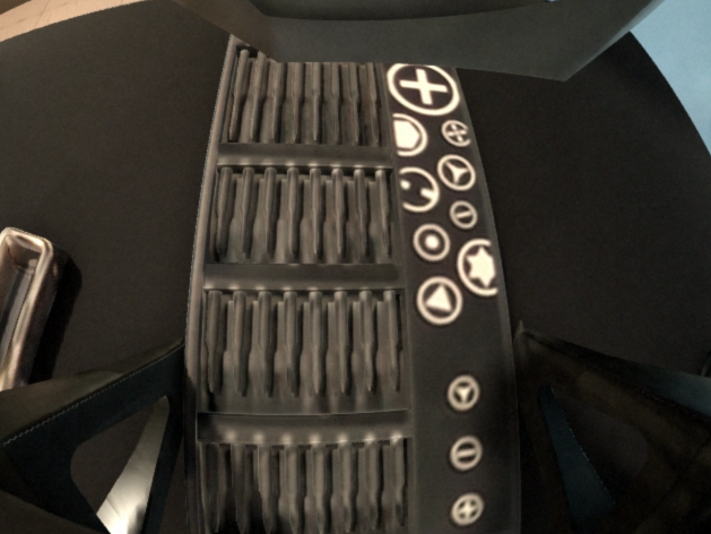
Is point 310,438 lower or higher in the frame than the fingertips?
Lower.
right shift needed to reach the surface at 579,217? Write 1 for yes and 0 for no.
1
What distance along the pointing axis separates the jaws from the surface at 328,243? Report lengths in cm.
About 2.0 cm.
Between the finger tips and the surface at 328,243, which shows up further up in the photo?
The surface at 328,243.
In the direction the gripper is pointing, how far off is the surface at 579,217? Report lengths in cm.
About 6.0 cm.
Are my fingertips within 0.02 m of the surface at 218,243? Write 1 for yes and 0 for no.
0
